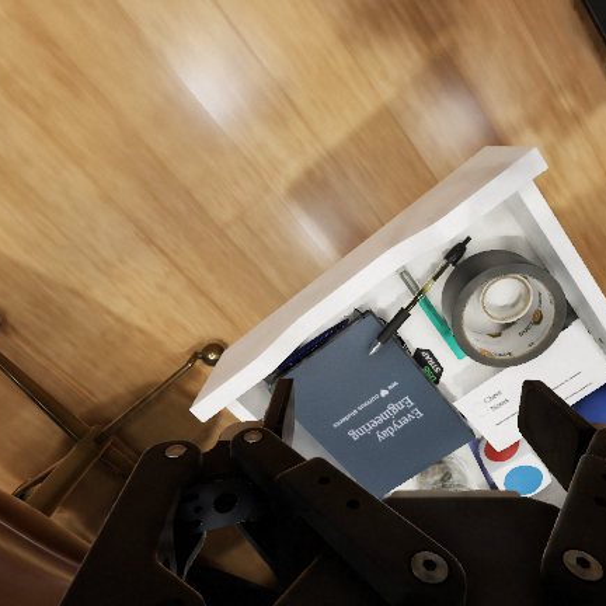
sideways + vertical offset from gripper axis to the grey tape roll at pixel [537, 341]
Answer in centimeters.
right by 15.2 cm and down by 4.9 cm
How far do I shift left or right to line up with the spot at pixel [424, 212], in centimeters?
right by 4.3 cm
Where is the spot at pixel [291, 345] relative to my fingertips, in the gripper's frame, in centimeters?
left by 6.4 cm, down by 4.1 cm and forward by 15.9 cm
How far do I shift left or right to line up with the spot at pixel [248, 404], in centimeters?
left by 11.0 cm
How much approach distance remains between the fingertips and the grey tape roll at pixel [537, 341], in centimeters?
18.7 cm
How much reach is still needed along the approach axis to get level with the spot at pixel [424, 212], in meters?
0.177 m
